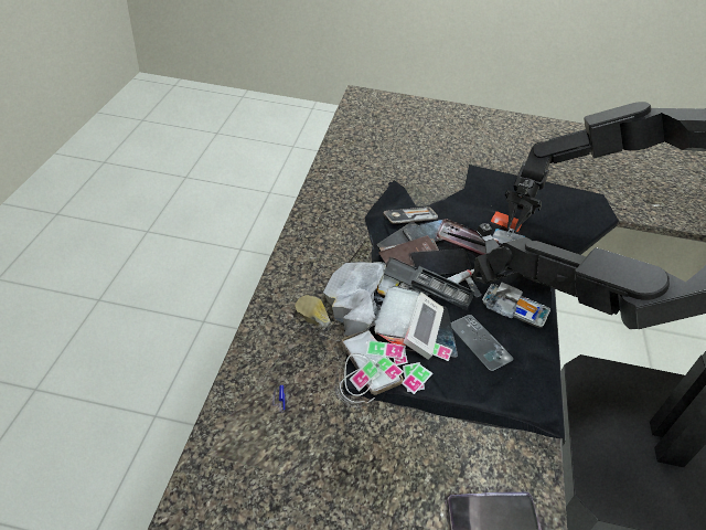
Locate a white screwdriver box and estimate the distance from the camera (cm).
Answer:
(423, 336), 138.3 cm

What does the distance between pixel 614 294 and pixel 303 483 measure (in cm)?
71.2

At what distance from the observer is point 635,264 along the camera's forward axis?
1.16 metres

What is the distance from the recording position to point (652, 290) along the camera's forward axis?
3.607 feet

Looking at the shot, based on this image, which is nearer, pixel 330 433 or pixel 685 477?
pixel 330 433

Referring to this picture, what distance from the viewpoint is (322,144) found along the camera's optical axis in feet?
6.67

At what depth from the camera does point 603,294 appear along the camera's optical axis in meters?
1.17

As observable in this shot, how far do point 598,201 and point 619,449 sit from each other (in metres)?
0.78

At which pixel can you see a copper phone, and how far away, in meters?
(399,253), 1.615 meters

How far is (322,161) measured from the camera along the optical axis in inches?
77.03

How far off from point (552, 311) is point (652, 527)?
28.13 inches

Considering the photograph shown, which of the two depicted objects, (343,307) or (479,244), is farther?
(479,244)

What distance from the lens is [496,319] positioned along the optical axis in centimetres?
150.4

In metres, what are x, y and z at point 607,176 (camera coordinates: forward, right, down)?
(2.020, 0.858, -0.300)

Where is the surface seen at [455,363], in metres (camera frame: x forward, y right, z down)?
(1.388, 0.237, 0.229)

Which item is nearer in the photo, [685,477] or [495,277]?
[495,277]

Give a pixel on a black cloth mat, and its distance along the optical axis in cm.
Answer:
(528, 384), 135.9 cm

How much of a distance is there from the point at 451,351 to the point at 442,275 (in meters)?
0.26

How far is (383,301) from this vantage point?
148.8 centimetres

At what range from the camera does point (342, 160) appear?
6.462 ft

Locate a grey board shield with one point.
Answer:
(512, 296)

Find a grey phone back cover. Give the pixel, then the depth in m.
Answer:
(499,356), 1.411 m
